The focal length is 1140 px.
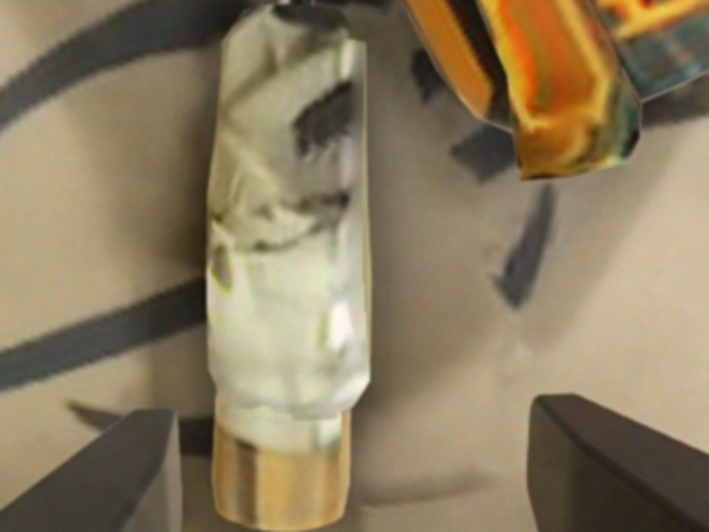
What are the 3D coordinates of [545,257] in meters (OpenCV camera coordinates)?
(0.038, -0.002, 0.230)

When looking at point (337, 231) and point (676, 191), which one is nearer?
point (337, 231)

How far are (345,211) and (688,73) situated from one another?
2.40 inches

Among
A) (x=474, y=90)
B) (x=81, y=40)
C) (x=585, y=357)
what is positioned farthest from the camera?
(x=585, y=357)

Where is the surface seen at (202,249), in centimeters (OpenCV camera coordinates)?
(-3.0, -0.3, 22.3)

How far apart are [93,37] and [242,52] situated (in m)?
0.035

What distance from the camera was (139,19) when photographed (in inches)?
8.36

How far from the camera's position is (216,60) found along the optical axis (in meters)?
0.215

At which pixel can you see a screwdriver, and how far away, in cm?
(302, 284), 19.5 cm

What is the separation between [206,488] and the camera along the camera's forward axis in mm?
234

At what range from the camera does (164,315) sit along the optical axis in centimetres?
22.5

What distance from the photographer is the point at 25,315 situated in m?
0.223

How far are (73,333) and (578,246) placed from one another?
0.334ft

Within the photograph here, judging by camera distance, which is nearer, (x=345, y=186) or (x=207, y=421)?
(x=345, y=186)

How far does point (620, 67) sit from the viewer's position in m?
0.161

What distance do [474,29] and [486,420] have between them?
9.5 centimetres

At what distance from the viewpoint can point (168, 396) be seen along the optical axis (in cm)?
22.9

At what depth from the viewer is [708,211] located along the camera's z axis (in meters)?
0.231
